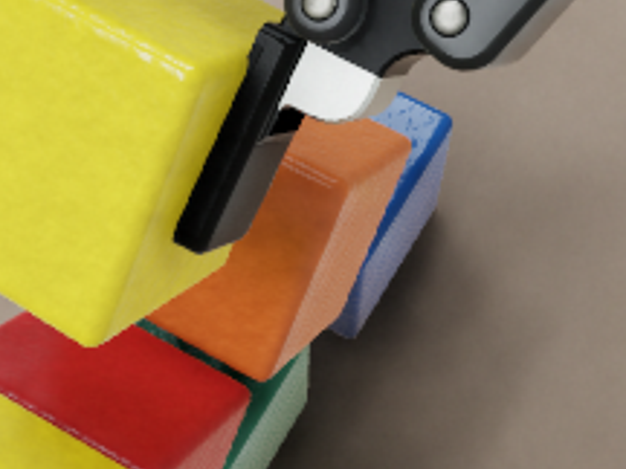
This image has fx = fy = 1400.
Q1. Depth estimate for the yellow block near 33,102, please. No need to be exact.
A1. approximately 0.20 meters

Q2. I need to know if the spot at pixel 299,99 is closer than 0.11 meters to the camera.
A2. no

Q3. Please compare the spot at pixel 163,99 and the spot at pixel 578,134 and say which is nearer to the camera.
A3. the spot at pixel 163,99

